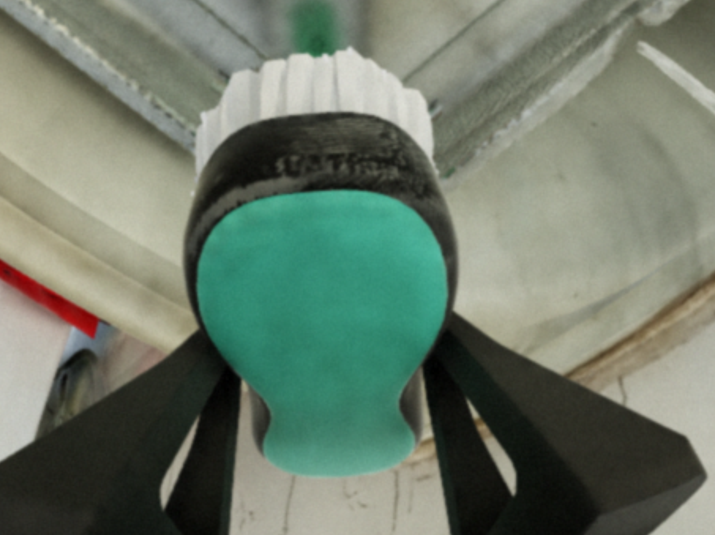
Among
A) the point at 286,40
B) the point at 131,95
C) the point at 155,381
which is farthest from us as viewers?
the point at 286,40

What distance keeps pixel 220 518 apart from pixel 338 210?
7.1 cm

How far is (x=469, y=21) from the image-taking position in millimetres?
164

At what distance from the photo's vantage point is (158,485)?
56mm

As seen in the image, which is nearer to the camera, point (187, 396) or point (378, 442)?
point (187, 396)

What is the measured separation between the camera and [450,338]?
0.089 meters

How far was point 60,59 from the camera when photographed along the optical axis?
135 millimetres

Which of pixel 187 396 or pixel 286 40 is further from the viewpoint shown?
pixel 286 40

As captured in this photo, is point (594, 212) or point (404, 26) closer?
point (404, 26)

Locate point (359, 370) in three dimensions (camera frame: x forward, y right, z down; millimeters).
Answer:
(86, 0, 20)

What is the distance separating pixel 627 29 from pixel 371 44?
0.108 meters

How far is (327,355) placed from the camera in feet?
0.270

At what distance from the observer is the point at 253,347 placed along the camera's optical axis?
79 mm

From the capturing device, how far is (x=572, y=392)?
62 mm

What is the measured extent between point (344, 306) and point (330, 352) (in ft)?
0.041

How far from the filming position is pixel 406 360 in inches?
3.37

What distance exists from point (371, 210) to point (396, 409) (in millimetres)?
57

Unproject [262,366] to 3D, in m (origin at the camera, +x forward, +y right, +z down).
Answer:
(0.083, -0.018, 0.019)

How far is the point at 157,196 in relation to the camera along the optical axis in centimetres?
16.2

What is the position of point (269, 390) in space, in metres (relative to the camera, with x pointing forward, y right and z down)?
(0.090, -0.018, 0.026)

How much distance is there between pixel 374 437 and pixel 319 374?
0.035 m

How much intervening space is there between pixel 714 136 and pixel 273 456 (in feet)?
0.864

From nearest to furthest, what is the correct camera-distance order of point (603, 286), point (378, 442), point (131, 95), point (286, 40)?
point (378, 442) → point (131, 95) → point (286, 40) → point (603, 286)
